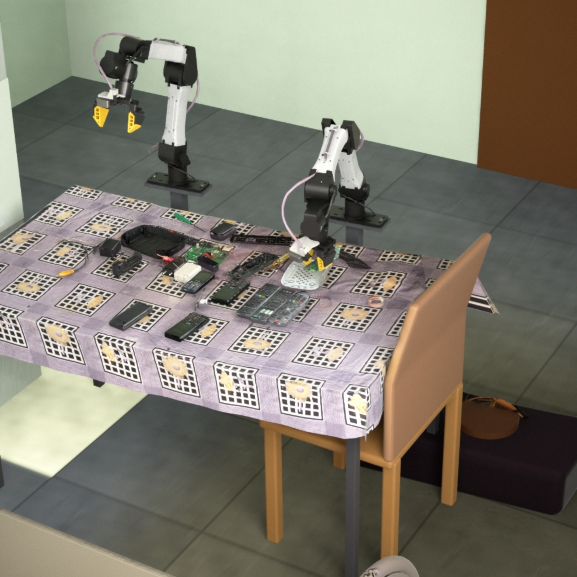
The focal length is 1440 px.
Q1. Tell me the distance from the viewpoint to point (215, 414).
A1. Measured from the camera, point (215, 414) is 484 centimetres away.

Q2. Please determine how far apart point (215, 414) and the black feature phone at pixel (226, 295) are.
A2. A straight line from point (215, 414) to the black feature phone at pixel (226, 295) would be 87 centimetres long.

Q3. How far is the black rounded case at pixel (222, 231) from where the picture was taken?
A3. Relative to the camera, the black rounded case at pixel (222, 231) sits at a depth of 439 centimetres.

Q4. Depth to the black router housing shell at pixel (147, 245), please.
A4. The estimated depth of the black router housing shell at pixel (147, 245) from the camera is 436 centimetres.

Q5. I'd like the distance from the camera to the black open remote casing at pixel (245, 269).
A5. The black open remote casing at pixel (245, 269) sits 420 centimetres from the camera.

Q6. Quick one: depth of the black feature phone at pixel (226, 295)?
A6. In camera coordinates, the black feature phone at pixel (226, 295) has a depth of 407 centimetres.

